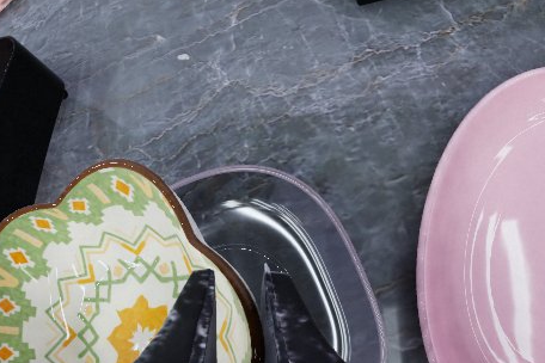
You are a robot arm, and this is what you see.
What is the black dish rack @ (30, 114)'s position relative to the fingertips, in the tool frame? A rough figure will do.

Move 12 cm left, 4 cm up and 12 cm forward.

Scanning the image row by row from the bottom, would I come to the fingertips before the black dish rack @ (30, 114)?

Yes.

